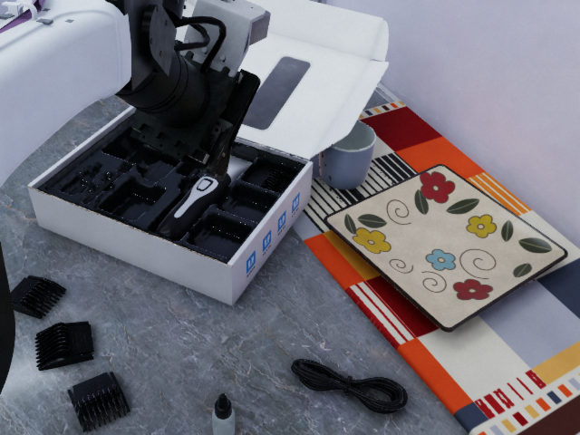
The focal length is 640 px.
Question: How far is it from the small translucent bottle near x=217, y=426 over to the beige square plate near x=464, y=254?
Answer: approximately 14.3 in

Question: What's the depth to the spot at pixel x=291, y=384?
Answer: approximately 24.7 in

Question: Based on this photo, what's the distance between the black comb attachment near x=58, y=349 and the black bundled cord near x=319, y=370?
Answer: approximately 10.1 in

Question: How far does the camera sit from the beige square plate near x=464, y=254?
Answer: approximately 30.1 in

Question: how far away is the small translucent bottle near x=217, y=426 from the camera in this shot
Answer: approximately 22.2 in

Question: Given the spot at pixel x=198, y=47 and the black comb attachment near x=58, y=349, return the one closer to the camera.
Answer: the spot at pixel x=198, y=47

Question: Check: the spot at pixel x=516, y=409 nearer than 40 in to camera?
Answer: yep

Question: Tell me how far into the scene the black bundled cord near x=319, y=370 sits, measured from the camera.
Answer: approximately 24.8 in

